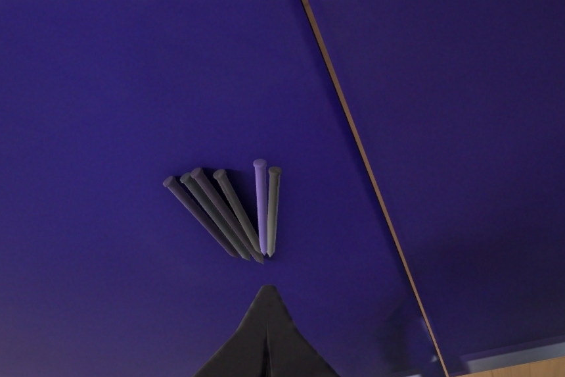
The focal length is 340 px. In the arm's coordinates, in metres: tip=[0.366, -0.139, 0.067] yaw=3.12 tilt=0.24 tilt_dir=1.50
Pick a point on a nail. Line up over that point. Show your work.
Nail: pixel (274, 187)
Spot straight below the gripper: (270, 228)
Gap right in the image ≈ 0.002 m
Gap up in the image ≈ 0.023 m
Image right, in the arm's axes = (cos(yaw), sin(yaw)) = (cos(3.12), sin(3.12)) = (-1.000, 0.022)
Image up, in the arm's axes = (-sin(yaw), cos(yaw)) = (-0.022, -1.000)
Move = gap right * image right + gap up * image up = 0.002 * (-1.000, 0.022) + 0.023 * (-0.022, -1.000) = (-0.003, -0.023) m
Target = tip + move = (0.366, -0.139) + (-0.003, -0.023) = (0.363, -0.162) m
Length of the move = sqrt((-0.003)^2 + (-0.023)^2) = 0.023 m
Lined up before the move (within 0.02 m)? 0.023 >= 0.02, so no
